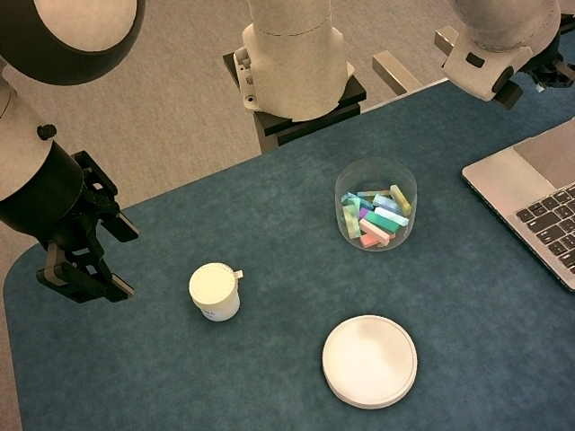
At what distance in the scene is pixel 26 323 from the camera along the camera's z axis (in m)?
0.69

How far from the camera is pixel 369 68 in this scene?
2045 millimetres

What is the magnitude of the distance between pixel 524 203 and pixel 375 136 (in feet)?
0.75

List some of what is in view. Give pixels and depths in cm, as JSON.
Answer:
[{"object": "ochre block", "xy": [394, 188], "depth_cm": 70.7}, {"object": "pale blue block", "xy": [383, 201], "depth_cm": 71.2}]

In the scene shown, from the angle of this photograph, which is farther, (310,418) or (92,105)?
(92,105)

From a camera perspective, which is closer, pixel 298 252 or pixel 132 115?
pixel 298 252

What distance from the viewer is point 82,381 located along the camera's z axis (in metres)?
0.63

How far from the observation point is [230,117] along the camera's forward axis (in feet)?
6.47

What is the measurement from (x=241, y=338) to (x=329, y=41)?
42.6cm

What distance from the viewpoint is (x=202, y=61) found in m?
2.19

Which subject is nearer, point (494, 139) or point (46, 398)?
point (46, 398)

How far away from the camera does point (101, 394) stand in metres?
0.62

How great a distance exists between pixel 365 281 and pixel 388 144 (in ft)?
0.76

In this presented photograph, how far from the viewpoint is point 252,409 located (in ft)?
1.94

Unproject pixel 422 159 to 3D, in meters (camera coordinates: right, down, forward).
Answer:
(0.189, -0.079, 0.773)

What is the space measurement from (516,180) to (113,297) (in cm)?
51.6

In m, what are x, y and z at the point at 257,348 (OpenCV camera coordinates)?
(-0.034, 0.152, 0.631)

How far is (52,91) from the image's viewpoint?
218.5 centimetres
